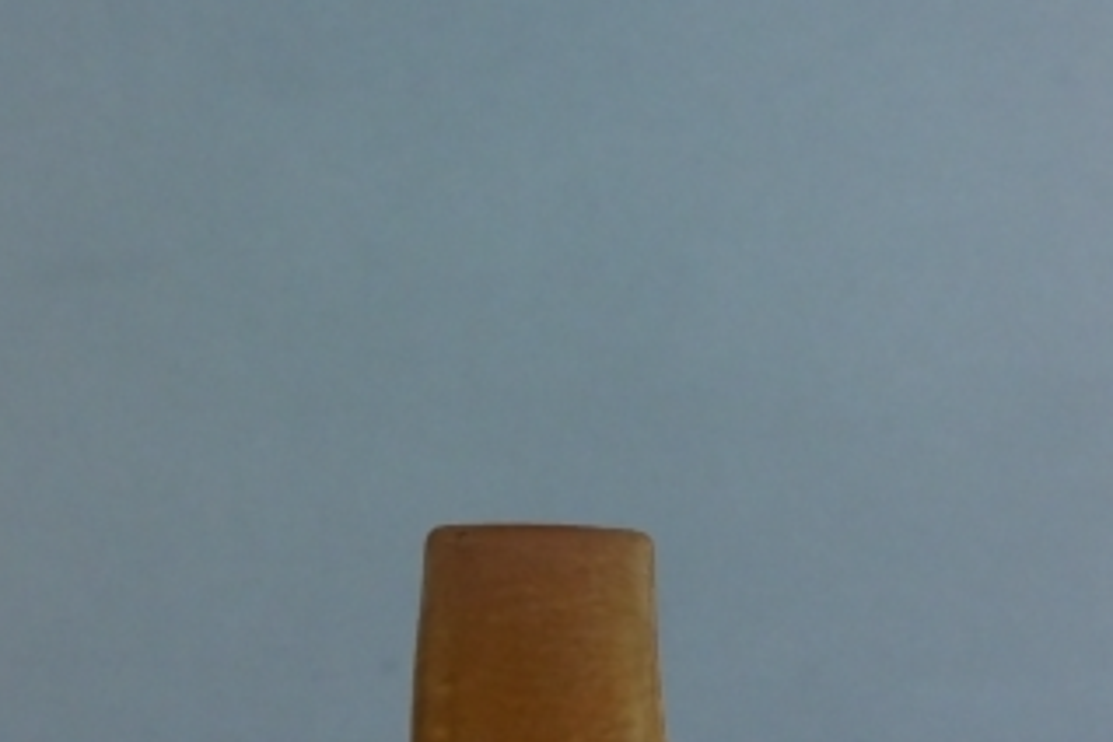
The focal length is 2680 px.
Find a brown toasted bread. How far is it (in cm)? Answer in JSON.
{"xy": [519, 670], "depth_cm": 19.4}
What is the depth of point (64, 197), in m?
0.478
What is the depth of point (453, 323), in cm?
48.8
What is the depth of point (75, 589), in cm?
51.0
